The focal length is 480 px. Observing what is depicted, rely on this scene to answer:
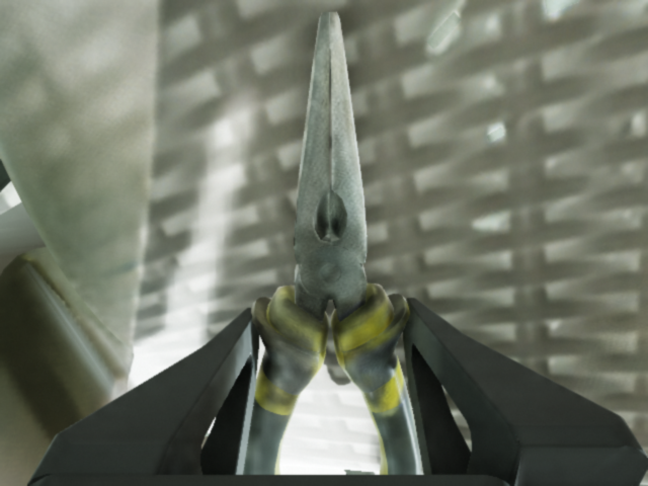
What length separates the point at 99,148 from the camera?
14.7 cm

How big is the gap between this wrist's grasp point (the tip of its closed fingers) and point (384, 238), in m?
0.038

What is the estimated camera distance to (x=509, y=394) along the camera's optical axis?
8.2 centimetres

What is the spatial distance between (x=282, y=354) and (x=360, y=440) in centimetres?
10.1

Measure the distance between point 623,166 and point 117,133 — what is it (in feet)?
0.523

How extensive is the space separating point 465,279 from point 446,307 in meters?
0.013

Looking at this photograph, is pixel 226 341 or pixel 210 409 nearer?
pixel 210 409

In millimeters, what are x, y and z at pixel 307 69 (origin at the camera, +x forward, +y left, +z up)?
(144, 5, 52)

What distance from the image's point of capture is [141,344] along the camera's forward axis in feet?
0.610

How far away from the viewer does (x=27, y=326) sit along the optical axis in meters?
0.164

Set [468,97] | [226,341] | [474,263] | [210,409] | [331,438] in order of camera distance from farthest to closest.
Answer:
[331,438] → [474,263] → [468,97] → [226,341] → [210,409]

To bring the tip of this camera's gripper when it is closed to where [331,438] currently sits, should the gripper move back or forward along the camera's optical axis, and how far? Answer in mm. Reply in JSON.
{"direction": "forward", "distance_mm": 67}

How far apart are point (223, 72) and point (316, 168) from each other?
48 mm

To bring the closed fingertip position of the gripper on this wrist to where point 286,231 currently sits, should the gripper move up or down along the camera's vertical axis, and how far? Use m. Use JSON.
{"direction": "up", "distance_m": 0.028}

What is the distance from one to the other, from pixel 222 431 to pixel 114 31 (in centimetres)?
11.3

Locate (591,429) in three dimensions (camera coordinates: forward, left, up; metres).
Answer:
(0.071, -0.040, -0.028)

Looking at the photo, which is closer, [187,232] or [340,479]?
[340,479]

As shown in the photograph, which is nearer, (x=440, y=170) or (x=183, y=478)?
(x=183, y=478)

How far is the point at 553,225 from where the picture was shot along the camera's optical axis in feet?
0.542

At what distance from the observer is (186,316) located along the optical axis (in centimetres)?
18.0

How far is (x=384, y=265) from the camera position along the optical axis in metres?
0.174

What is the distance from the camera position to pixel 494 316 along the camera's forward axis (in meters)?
0.180

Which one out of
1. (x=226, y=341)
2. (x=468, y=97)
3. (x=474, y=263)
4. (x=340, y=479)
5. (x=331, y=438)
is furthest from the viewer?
(x=331, y=438)

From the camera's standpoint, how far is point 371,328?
0.135 metres

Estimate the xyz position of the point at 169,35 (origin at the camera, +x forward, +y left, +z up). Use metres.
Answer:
(0.136, 0.044, 0.059)

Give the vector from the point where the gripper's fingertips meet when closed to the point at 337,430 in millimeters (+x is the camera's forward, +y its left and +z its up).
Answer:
(64, -4, -59)

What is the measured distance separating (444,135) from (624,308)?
9.2 centimetres
